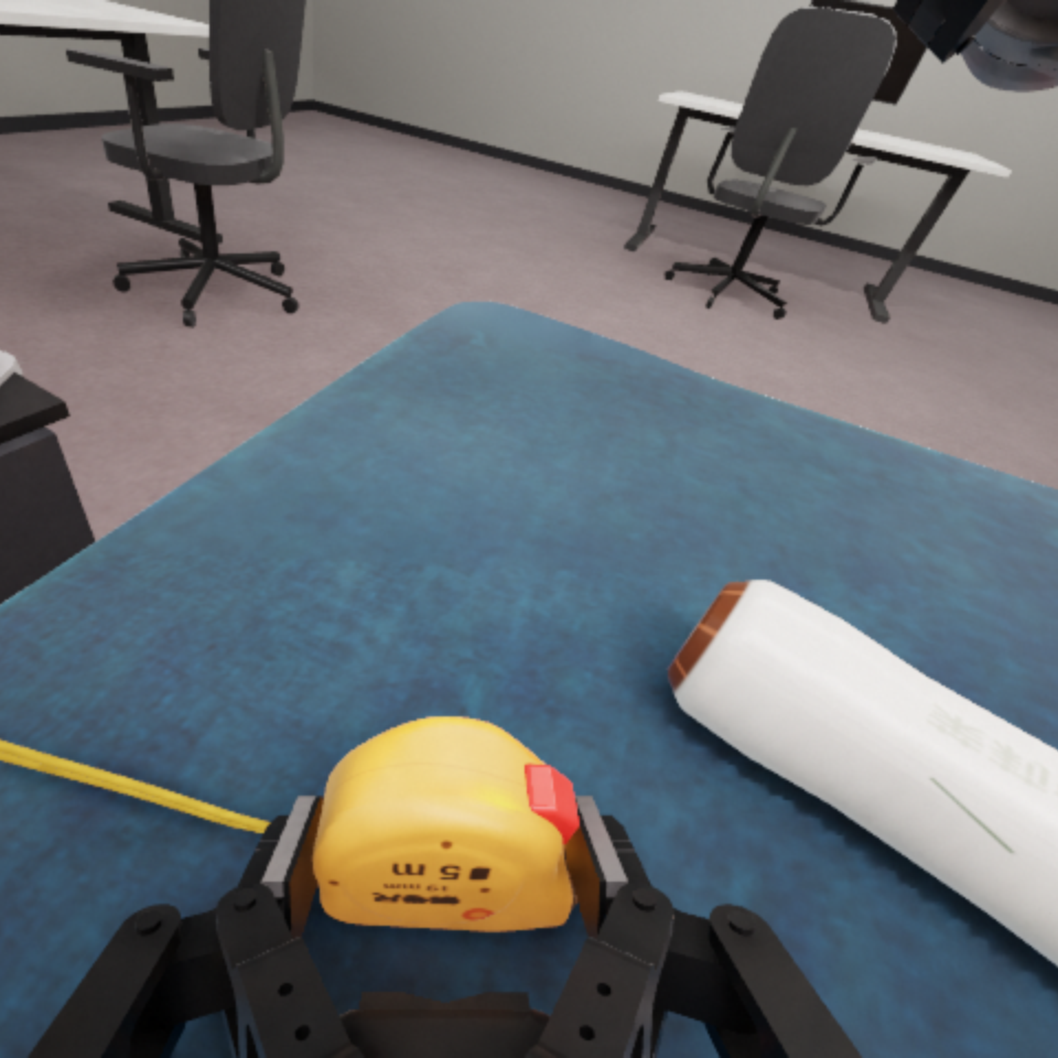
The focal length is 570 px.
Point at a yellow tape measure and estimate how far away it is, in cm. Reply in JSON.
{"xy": [483, 807], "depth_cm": 13.8}
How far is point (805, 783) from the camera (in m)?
0.205
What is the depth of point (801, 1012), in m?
0.101
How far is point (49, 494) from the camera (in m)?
0.338
